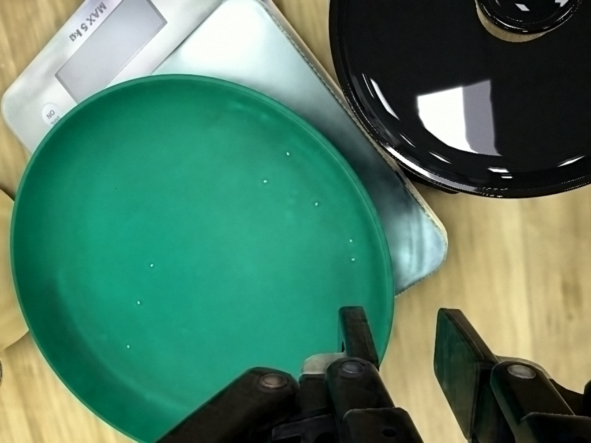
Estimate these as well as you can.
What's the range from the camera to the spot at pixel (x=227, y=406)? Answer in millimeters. 105
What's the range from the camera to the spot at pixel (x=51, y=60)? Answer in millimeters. 269
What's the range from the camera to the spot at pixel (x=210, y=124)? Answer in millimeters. 245
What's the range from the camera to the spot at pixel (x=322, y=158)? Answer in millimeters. 231
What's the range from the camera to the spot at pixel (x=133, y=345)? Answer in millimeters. 284
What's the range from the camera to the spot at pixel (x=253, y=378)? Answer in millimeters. 116
